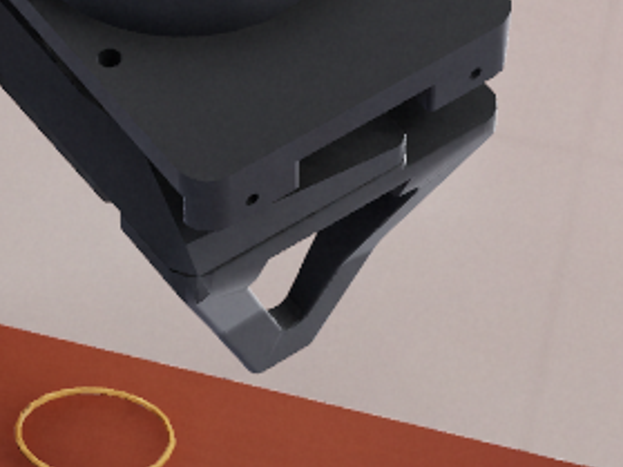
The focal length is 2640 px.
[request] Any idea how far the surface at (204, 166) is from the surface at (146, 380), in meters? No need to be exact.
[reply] Roughly 0.19 m in a straight line.
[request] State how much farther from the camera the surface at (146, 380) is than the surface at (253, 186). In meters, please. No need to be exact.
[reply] 0.18 m, approximately.
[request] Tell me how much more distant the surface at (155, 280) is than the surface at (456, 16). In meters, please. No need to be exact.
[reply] by 1.17 m
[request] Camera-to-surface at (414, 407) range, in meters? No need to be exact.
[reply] 1.56 m or so.
